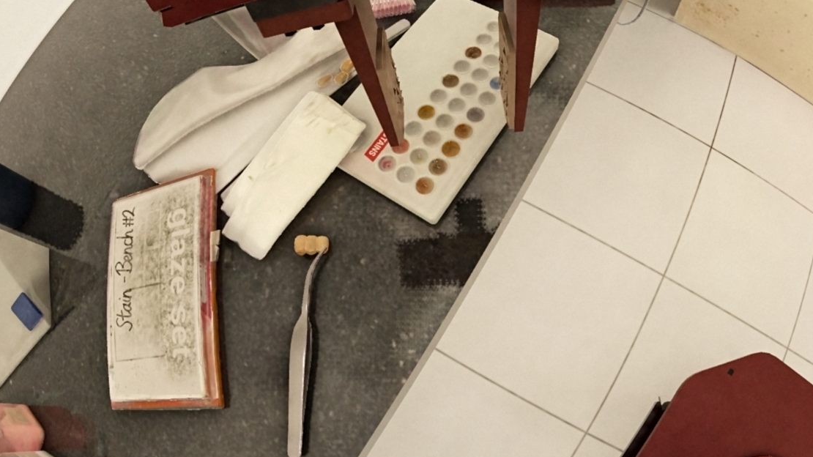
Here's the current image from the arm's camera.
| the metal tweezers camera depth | 22.9 cm. |
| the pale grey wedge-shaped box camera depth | 24.3 cm. |
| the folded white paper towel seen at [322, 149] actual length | 10.7 cm. |
